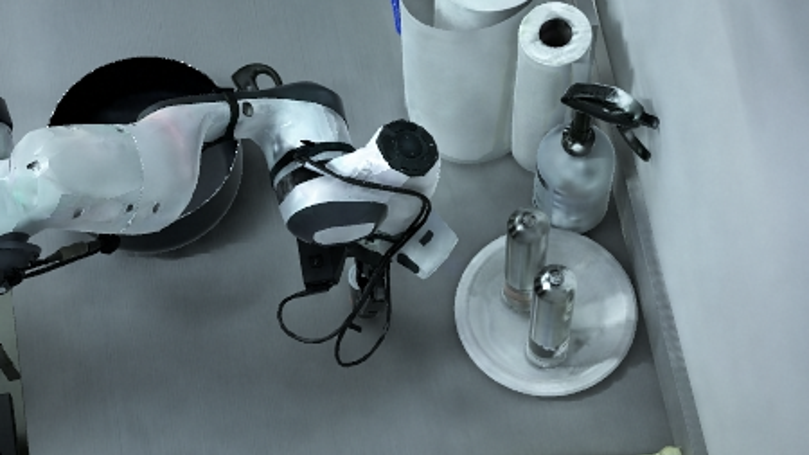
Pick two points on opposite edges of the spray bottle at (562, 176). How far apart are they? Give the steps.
True span ≈ 9.4 cm
Endpoints: (535, 173), (611, 183)
Span in pixels = √((611 − 535)² + (183 − 173)²) = 77 px
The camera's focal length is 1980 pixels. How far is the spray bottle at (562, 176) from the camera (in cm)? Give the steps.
Depth = focal length × true span ÷ span in pixels = 1980 × 9.4 ÷ 77 = 241.7 cm
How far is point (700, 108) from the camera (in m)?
2.06
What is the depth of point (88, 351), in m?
2.47
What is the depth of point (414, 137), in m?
2.13
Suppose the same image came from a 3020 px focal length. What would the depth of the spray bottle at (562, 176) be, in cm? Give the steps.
Depth = focal length × true span ÷ span in pixels = 3020 × 9.4 ÷ 77 = 368.7 cm
